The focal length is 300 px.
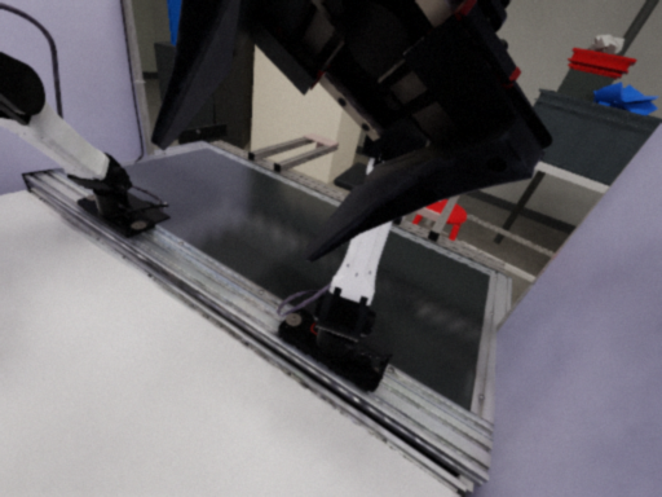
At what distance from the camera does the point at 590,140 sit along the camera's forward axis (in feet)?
4.759

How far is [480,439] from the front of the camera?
1.538 ft

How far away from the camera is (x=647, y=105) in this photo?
132.8 cm

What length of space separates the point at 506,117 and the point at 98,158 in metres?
0.716

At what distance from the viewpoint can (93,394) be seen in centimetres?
41.3

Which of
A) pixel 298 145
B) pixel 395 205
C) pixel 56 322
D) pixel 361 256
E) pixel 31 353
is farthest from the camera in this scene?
pixel 298 145

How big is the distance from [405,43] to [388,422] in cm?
51.5

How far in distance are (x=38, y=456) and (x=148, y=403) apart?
0.114 meters

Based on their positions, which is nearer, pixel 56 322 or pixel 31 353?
pixel 31 353

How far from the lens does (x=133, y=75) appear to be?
2.870 feet

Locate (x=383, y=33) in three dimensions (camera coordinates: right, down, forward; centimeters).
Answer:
(2.3, -9.3, 12.8)

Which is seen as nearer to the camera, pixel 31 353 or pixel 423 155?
pixel 423 155

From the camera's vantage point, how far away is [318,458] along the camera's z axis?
40.4 centimetres

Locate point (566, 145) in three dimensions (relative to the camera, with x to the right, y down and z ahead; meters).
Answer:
(1.207, -0.526, 1.515)

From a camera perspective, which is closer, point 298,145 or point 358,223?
point 358,223

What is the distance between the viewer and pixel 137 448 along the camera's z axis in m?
0.374

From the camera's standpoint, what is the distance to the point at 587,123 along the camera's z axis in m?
1.434

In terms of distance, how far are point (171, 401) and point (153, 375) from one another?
0.054m

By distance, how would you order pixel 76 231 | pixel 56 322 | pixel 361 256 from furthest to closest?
pixel 76 231 → pixel 56 322 → pixel 361 256

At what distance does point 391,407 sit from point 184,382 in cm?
32.9

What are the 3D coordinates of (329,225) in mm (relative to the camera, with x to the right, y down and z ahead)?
(-1, -14, 177)

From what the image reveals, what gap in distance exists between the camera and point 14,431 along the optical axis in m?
0.364

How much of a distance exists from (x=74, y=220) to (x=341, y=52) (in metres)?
0.836
